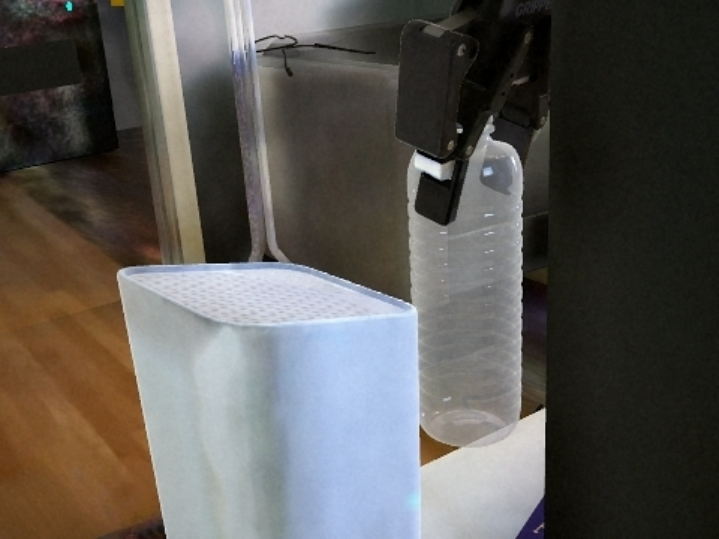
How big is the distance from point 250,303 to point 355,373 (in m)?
0.053

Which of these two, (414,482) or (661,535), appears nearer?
(661,535)

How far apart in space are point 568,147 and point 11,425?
204.4 cm

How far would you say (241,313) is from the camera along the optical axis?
37.1cm

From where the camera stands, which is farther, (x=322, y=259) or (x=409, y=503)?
(x=322, y=259)

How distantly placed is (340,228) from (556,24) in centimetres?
198.3

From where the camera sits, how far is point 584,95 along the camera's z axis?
0.769ft

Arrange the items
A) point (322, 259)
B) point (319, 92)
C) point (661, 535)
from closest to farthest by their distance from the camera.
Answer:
point (661, 535) < point (319, 92) < point (322, 259)

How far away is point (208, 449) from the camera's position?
0.377m

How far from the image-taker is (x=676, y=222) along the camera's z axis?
0.210 metres

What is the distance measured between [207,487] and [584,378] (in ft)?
0.634

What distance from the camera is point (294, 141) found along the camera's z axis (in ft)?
7.616

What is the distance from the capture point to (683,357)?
21.5cm

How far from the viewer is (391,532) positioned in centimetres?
42.2

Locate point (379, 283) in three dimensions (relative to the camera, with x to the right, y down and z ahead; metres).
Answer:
(0.046, 0.033, 2.124)

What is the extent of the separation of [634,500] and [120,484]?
1691 mm

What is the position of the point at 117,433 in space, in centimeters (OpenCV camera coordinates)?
(-52.9, 35.9, 200.0)

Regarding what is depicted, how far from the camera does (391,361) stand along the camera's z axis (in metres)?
0.394

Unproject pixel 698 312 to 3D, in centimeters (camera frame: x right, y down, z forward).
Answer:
(7.4, 0.9, 20.7)

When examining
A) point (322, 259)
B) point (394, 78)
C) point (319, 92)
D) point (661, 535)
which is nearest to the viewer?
point (661, 535)

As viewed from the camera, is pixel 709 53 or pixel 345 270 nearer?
pixel 709 53

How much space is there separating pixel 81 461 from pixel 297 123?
954 mm

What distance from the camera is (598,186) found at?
23.6 centimetres
